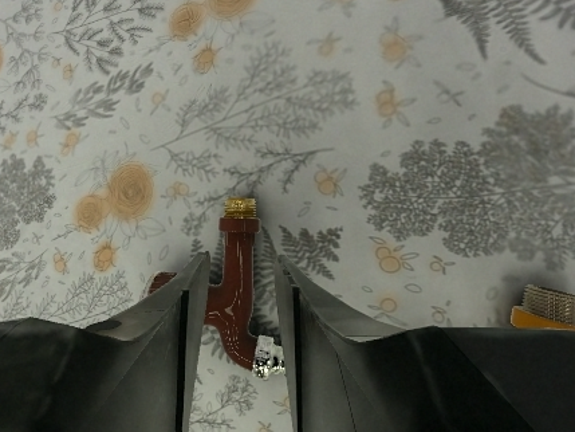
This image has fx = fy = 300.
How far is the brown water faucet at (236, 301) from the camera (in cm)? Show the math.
Actual size ≈ 9.3 cm
Opposite edges: (222, 217), (249, 370)
Apparent size = sqrt((249 - 222)^2 + (370 - 217)^2) = 155 px
Distance = focal length * actual size / apparent size = 300 * 9.3 / 155 = 18.0 cm
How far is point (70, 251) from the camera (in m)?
0.250
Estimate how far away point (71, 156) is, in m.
0.259
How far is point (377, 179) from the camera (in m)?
0.187
